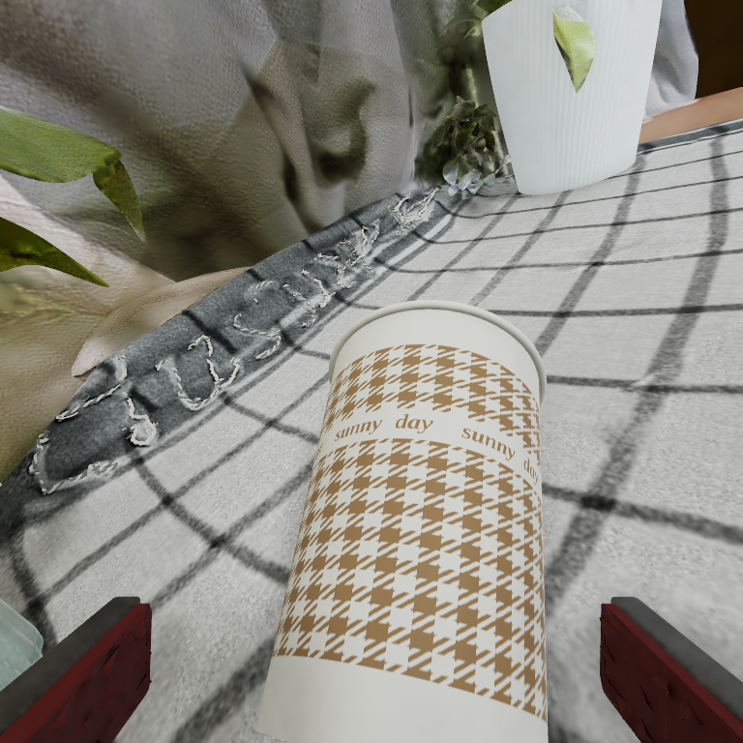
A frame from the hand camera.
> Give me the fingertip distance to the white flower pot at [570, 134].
The gap between the jaw tips and the white flower pot at [570, 134] is about 0.417 m.
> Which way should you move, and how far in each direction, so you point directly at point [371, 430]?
You point straight at point [371, 430] after moving 0.001 m to the left and 0.039 m up.
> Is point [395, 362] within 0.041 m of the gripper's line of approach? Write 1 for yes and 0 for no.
0
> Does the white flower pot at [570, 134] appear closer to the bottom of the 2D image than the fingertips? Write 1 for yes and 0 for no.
0.
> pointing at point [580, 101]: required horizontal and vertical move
Along its own axes, the gripper should go toward point [580, 101] by 0.179 m to the right and 0.287 m up.
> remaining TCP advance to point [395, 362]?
Ignoring sideways offset, point [395, 362] is ahead of the fingertips along the gripper's pointing direction by 0.026 m.
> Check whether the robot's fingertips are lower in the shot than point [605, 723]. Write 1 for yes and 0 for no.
0.
